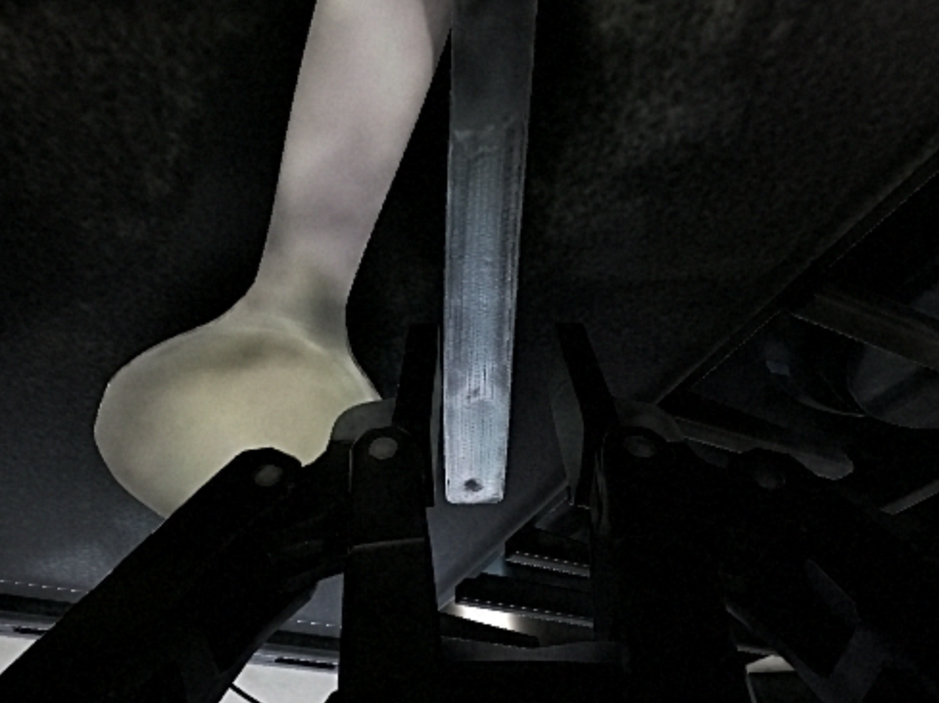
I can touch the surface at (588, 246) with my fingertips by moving 24 mm to the right, 24 mm up and 15 mm forward.
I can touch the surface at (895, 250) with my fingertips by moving 145 mm to the right, 0 mm up and 62 mm forward.
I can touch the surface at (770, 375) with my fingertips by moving 134 mm to the right, 75 mm down and 88 mm forward.
